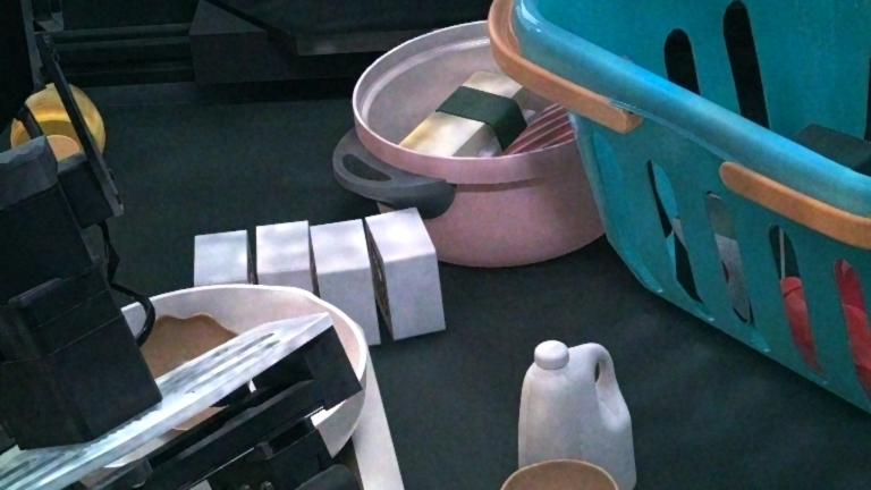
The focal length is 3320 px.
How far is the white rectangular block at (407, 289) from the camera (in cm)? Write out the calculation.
Actual span ≈ 5.0 cm
Endpoints: (396, 211), (414, 336)
Span in the image = sqrt((414 - 396)^2 + (336 - 211)^2) = 126 px
Distance = focal length * actual span / span in the image = 3320 * 5.0 / 126 = 131.7 cm
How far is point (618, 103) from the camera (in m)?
1.18
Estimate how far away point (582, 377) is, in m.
1.15
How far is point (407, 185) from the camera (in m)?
1.29
